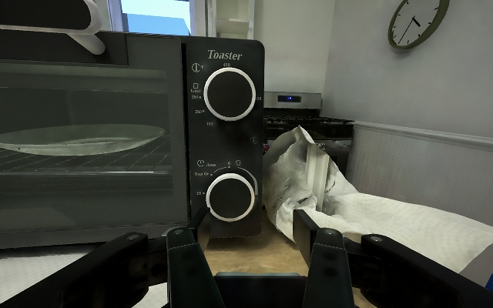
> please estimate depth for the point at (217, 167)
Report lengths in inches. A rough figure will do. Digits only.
7
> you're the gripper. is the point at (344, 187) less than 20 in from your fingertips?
Yes
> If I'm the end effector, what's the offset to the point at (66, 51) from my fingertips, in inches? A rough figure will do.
6 left, 5 up, 0 forward
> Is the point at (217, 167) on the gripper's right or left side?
left
